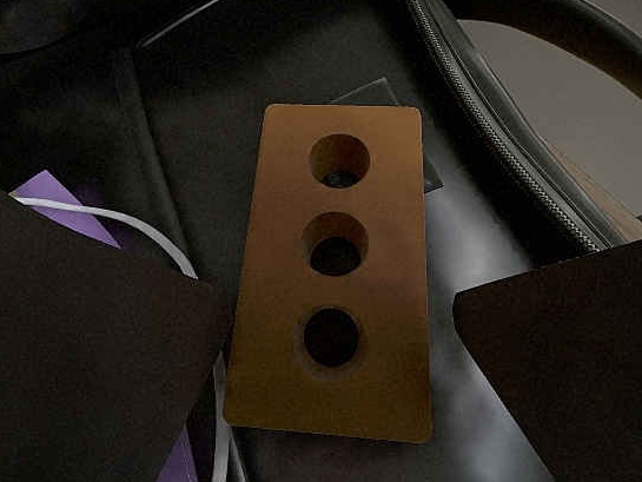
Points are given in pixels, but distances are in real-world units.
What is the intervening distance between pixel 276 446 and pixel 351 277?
64 mm

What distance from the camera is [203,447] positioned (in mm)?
101

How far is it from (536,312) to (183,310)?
0.076 m

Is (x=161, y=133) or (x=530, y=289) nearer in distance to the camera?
(x=530, y=289)

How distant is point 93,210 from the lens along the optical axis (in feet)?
0.396

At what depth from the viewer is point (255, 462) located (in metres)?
0.100

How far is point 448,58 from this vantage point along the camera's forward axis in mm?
106

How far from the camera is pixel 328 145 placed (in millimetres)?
103

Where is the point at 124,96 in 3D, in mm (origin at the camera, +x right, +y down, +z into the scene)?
(-101, -75, 149)

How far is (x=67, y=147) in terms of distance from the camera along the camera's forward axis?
144 mm

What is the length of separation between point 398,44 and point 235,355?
143mm

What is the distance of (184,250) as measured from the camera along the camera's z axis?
12.5 cm

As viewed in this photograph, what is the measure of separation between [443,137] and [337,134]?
0.046 metres

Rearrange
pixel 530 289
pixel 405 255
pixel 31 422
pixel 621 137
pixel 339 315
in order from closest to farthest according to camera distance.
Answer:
pixel 31 422, pixel 530 289, pixel 405 255, pixel 339 315, pixel 621 137

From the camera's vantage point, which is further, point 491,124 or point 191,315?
point 491,124

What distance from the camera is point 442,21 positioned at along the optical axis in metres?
0.117

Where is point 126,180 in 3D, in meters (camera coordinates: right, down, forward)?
(-0.091, -0.029, 0.137)
